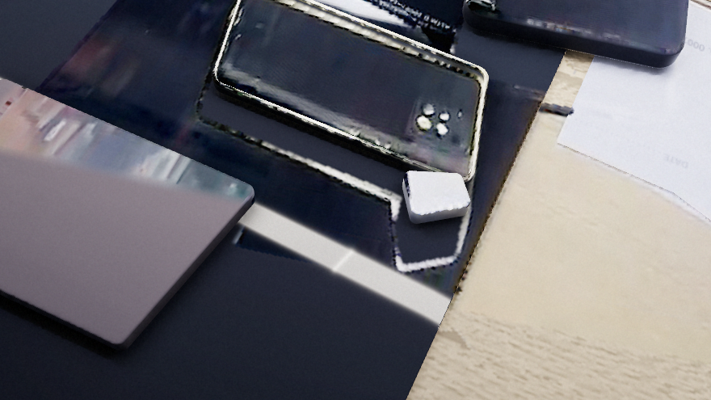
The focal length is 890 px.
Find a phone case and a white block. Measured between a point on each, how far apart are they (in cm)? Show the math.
Phone case: at (293, 35), depth ≈ 55.9 cm
White block: at (452, 201), depth ≈ 50.3 cm
Difference across the image ≈ 13.7 cm
Depth difference = 55.9 - 50.3 = 5.6 cm
Total distance = √(difference across the image² + depth difference²) = √(13.7² + 5.6²) = 14.8 cm
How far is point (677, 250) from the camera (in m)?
0.518
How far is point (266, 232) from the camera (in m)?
0.500
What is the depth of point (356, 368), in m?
0.465
